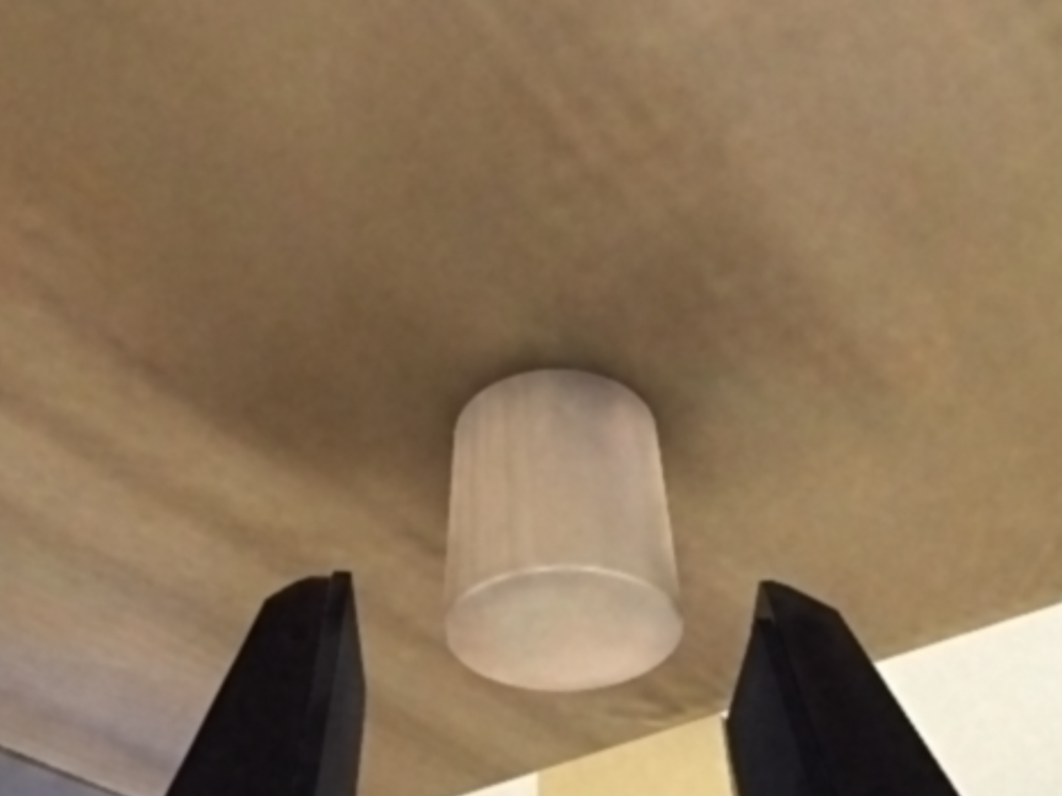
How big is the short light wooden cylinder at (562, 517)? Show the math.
Actual span ≈ 4.1 cm
Endpoints: (562, 370), (562, 691)
Span in pixels = 691 - 370 = 321 px
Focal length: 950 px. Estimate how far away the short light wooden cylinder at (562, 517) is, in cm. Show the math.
Depth = focal length * actual span / span in pixels = 950 * 4.1 / 321 = 12.1 cm
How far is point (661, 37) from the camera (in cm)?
9.8
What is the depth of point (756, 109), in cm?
10.4
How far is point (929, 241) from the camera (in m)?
0.116
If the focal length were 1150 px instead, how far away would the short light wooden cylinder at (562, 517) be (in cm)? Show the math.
Depth = focal length * actual span / span in pixels = 1150 * 4.1 / 321 = 14.7 cm
